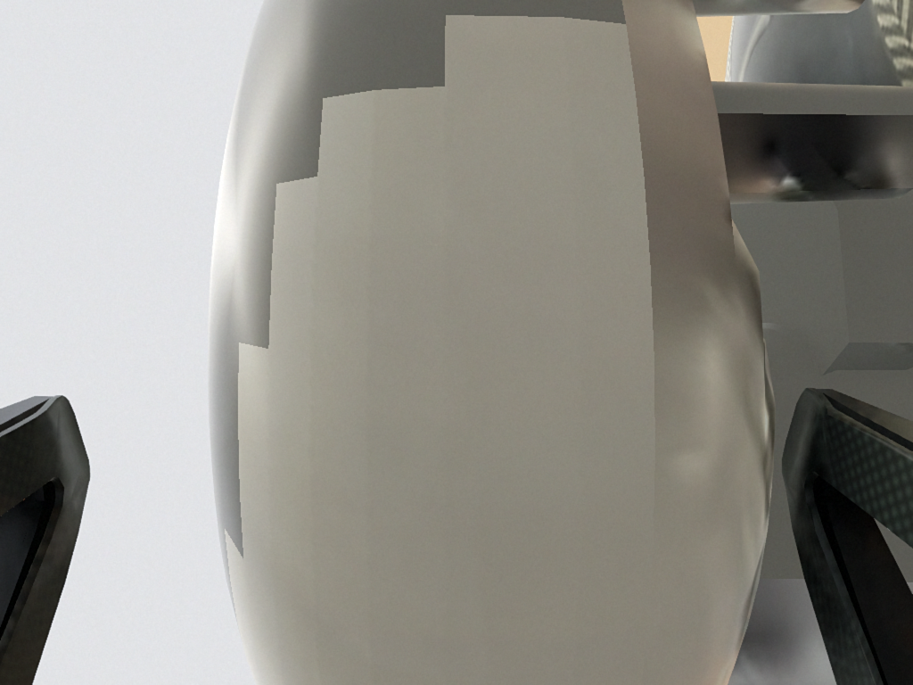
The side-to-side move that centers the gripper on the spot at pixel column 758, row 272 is 4 cm right.
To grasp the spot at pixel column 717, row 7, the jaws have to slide right.
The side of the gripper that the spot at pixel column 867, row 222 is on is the right.
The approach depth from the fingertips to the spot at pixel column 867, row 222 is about 6 cm.
